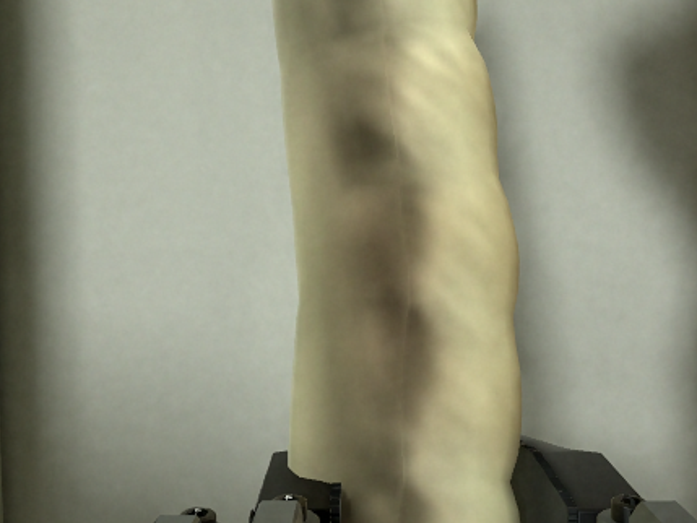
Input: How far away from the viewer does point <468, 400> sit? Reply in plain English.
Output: 12.4 centimetres from the camera.
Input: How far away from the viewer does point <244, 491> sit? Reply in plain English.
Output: 40.5 centimetres from the camera.
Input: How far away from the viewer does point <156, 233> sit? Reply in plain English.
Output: 40.4 centimetres from the camera.
